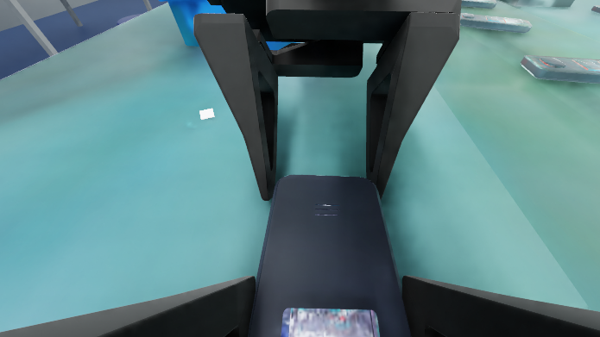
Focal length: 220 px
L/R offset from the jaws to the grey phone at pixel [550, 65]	257 millimetres to the right
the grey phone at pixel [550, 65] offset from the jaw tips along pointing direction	180 millimetres
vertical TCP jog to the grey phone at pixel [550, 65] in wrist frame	150 millimetres up
